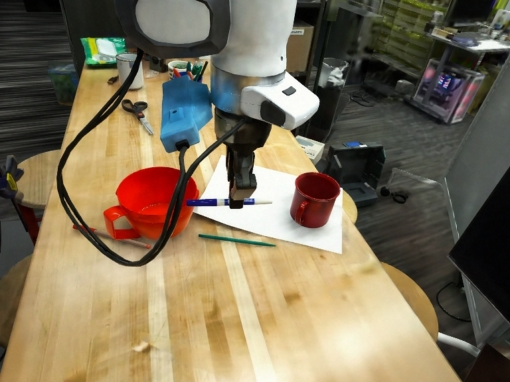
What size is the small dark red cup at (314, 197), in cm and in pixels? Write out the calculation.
Real span ≈ 11.4 cm
Edge pixels: (307, 227), (321, 173)
Span in the image = √((321 - 307)² + (227 - 173)²) = 56 px
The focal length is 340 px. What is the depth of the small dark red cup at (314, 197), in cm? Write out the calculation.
Distance from the camera = focal length · real span / span in the image = 340 · 11.4 / 56 = 69.2 cm
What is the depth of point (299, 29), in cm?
193.1
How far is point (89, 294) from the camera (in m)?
0.52
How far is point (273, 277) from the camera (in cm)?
57.9
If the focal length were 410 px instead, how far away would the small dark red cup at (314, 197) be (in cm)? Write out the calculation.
Distance from the camera = focal length · real span / span in the image = 410 · 11.4 / 56 = 83.5 cm
